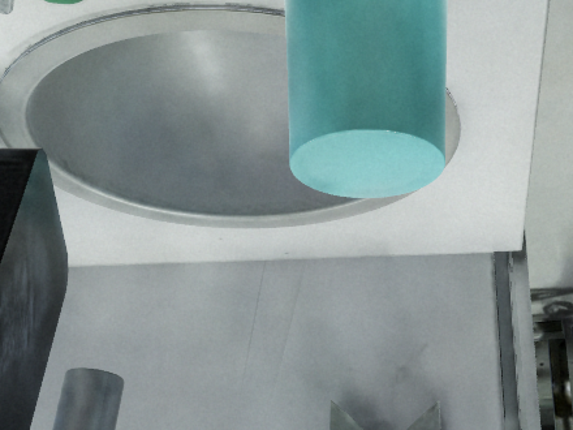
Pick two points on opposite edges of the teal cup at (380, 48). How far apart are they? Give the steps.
Physical span: about 4.1 cm
Edge pixels: (286, 48), (446, 48)
Span in the image = 446 - 286 = 160 px
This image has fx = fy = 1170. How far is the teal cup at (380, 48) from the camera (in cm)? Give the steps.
Distance from the camera = focal length * physical span / span in the image = 1170 * 4.1 / 160 = 30.0 cm
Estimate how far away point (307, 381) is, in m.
0.50
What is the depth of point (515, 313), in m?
0.51
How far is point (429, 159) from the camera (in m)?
0.29
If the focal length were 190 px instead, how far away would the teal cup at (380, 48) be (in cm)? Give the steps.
Distance from the camera = focal length * physical span / span in the image = 190 * 4.1 / 160 = 4.9 cm
